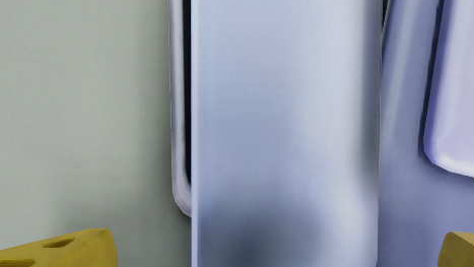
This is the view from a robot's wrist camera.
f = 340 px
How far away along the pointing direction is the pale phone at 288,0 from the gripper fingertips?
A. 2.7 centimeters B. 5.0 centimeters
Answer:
B. 5.0 centimeters
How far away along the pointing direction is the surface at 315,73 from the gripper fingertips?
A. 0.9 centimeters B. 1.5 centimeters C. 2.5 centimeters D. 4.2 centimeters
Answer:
D. 4.2 centimeters
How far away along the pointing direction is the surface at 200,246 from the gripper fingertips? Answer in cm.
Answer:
2.2 centimeters
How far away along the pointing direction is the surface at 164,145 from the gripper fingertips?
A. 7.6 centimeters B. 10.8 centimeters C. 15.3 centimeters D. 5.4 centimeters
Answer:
D. 5.4 centimeters
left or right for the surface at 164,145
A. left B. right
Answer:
A. left
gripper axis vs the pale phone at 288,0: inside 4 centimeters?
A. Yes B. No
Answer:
B. No
